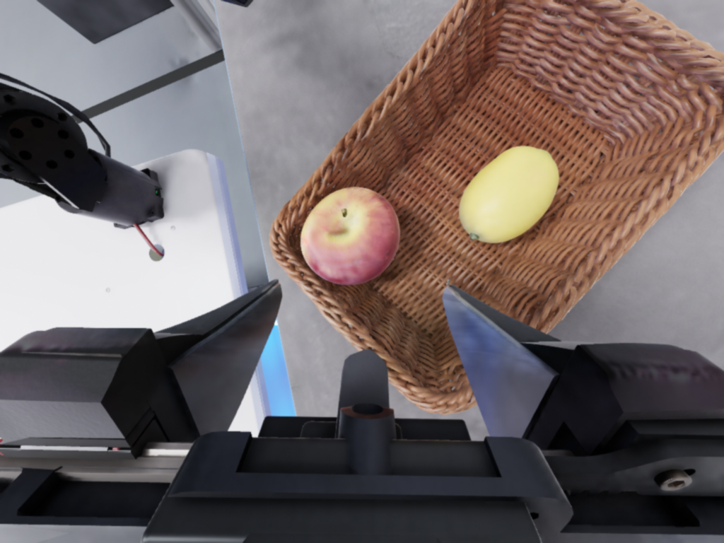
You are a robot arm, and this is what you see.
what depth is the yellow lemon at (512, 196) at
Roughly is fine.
~0.17 m
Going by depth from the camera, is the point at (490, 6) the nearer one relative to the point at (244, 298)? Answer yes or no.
no
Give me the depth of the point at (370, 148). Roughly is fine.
~0.21 m
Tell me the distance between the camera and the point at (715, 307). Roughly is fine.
~0.21 m
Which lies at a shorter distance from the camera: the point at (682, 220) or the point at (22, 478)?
the point at (22, 478)
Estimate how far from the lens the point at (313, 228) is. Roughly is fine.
~0.18 m
